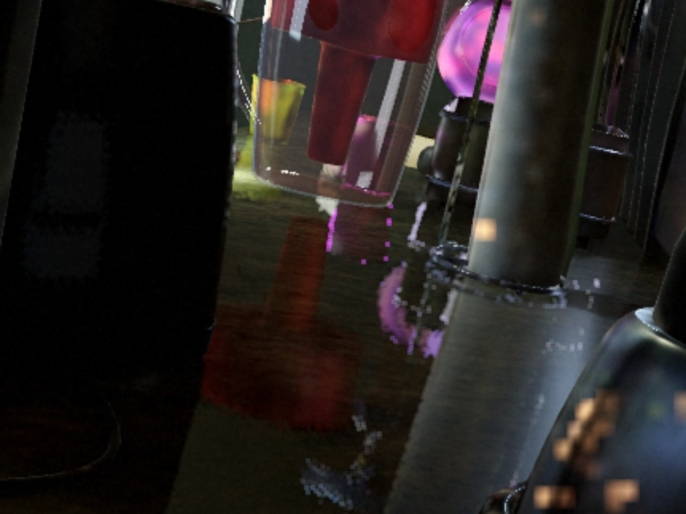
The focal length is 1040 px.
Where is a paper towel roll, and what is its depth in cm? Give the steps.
Position in the image: (546, 59)
Endpoints: (493, 107), (593, 124)
Span in the image = √((593 - 493)² + (124 - 107)²) = 101 px
Actual span ≈ 9.2 cm
Distance from the camera = focal length · actual span / span in the image = 1040 · 9.2 / 101 = 94.7 cm
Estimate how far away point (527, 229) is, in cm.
88.3
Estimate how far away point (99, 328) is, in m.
0.494
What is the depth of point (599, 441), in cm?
27.1
